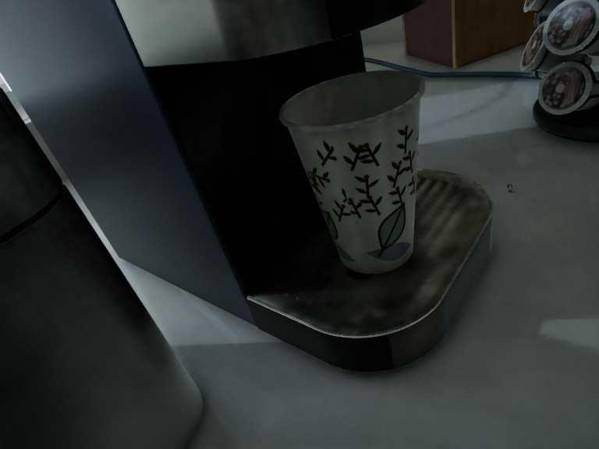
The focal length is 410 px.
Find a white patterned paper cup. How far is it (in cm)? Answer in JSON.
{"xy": [362, 182], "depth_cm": 22.9}
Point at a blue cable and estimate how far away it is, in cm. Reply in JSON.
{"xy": [503, 75], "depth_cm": 60.6}
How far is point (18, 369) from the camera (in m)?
0.169
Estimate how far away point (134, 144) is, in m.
0.262
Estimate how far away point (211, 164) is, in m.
0.248
